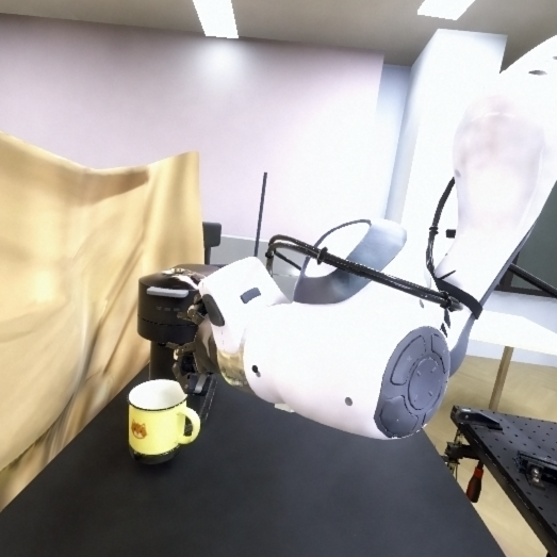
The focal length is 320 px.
Is pixel (331, 233) nearer the camera than the yellow mug at (146, 433), or is it the reverse? pixel (331, 233)
depth of the round drip tray at (134, 454)
Round it. 51 cm
What's the depth of pixel (244, 510) in this frame? Round it. 47 cm
